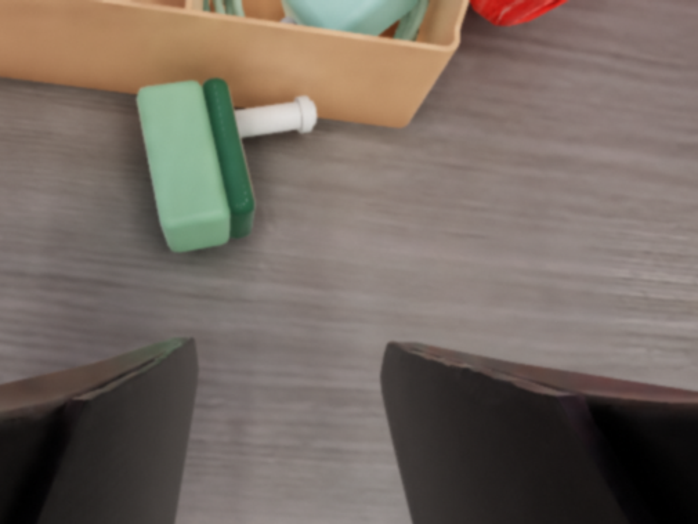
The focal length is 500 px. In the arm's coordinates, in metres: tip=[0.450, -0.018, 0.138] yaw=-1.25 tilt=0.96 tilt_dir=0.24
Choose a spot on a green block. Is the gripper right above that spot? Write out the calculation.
Green block: at (177, 138)
Spot straight below the gripper: (268, 361)
Error right in the picture ≈ -0.031 m
Error up in the picture ≈ 0.063 m
Picture right, in the arm's axes = (cos(yaw), sin(yaw)) = (cos(-1.25), sin(-1.25)) = (0.315, -0.949)
Picture up, in the arm's axes = (-sin(yaw), cos(yaw)) = (0.949, 0.315)
Move = error right · picture right + error up · picture up = -0.031 · (0.315, -0.949) + 0.063 · (0.949, 0.315) = (0.050, 0.049) m
Target = tip + move = (0.450, -0.018) + (0.050, 0.049) = (0.500, 0.031) m
Length of the move = √(0.050² + 0.049²) = 0.070 m
Lined up (within 0.02 m)? 0.070 ≥ 0.02, so no
